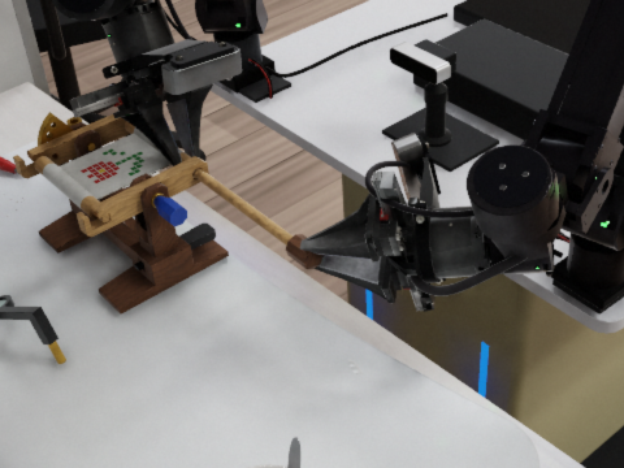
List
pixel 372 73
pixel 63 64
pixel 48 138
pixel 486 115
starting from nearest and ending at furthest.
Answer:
1. pixel 48 138
2. pixel 486 115
3. pixel 372 73
4. pixel 63 64

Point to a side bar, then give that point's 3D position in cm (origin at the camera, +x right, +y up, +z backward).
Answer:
[178, 183], at (-12.3, 4.6, -93.6)

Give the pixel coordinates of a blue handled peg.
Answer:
(176,209)

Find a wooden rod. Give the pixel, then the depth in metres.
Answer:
(278, 232), 0.862 metres

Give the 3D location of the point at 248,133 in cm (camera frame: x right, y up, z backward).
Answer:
(-16.7, 26.8, -268.0)

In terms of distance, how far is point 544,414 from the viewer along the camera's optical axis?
140.2cm

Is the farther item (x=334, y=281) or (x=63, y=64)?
(x=63, y=64)

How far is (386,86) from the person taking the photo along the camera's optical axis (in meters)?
1.350

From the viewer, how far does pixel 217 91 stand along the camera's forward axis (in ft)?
4.538

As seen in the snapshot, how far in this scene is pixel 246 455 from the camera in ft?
2.653

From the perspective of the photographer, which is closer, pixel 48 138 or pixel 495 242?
pixel 495 242

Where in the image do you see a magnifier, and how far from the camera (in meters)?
(44, 332), 0.884 meters

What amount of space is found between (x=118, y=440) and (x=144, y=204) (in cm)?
21.2

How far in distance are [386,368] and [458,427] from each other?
0.088 m

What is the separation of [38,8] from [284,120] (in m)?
1.151

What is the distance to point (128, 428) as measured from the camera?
2.753 ft

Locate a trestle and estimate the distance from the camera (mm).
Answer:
(128, 290), 958 mm

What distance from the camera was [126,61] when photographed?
0.911 m

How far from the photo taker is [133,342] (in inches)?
36.16

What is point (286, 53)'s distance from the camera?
1436 millimetres

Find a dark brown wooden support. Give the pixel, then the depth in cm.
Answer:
[151, 238], 93.5 cm

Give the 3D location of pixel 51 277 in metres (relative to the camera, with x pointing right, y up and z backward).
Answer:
(-0.256, -0.043, -0.997)

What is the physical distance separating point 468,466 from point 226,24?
2.342 ft
